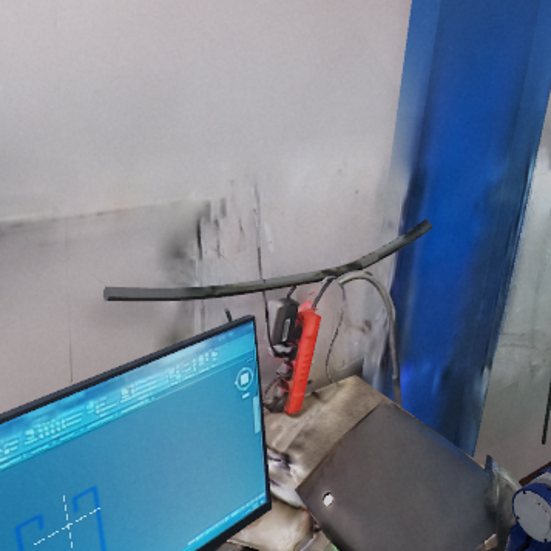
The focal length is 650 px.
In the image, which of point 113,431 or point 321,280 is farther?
point 321,280

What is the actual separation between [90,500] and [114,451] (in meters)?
0.055

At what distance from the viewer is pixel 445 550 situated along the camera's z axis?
942mm

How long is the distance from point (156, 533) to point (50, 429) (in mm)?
209

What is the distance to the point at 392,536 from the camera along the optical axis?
3.183 ft

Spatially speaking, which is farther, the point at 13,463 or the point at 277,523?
the point at 277,523

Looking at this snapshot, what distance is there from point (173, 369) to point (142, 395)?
0.048m

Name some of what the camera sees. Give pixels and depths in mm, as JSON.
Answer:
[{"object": "cable", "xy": [221, 292], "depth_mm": 1109}, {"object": "red power strip", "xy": [300, 377], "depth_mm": 1251}, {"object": "dark grey power adapter", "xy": [283, 310], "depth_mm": 1188}, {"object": "dark flat rectangular slab", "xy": [434, 494], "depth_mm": 1032}]

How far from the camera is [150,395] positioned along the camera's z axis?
2.524 feet

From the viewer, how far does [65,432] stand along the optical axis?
0.701 metres

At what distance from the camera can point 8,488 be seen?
2.189 feet

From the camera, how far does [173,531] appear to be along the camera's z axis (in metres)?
0.824

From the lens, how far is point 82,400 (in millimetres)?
709

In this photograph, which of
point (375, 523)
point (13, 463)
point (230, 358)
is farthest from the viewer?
point (375, 523)

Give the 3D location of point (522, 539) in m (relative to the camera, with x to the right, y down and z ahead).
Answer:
(0.237, 0.253, 0.645)

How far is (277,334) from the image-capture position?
120.1 centimetres

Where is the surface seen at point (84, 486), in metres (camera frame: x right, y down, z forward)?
(-0.206, 0.228, 0.727)

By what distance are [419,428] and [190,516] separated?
487mm
